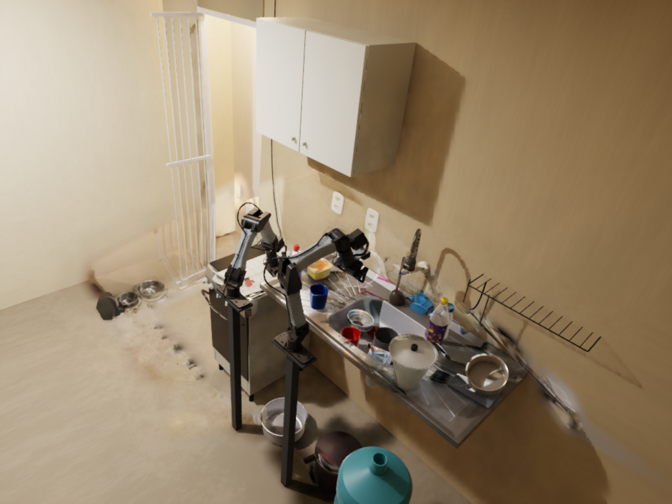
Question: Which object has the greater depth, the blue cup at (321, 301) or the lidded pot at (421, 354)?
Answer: blue cup

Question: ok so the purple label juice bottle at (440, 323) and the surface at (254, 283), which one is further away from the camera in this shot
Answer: surface at (254, 283)

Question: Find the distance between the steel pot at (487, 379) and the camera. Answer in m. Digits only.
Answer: 1.94

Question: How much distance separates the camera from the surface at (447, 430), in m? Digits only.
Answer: 1.76

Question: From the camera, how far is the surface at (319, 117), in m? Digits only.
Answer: 2.09

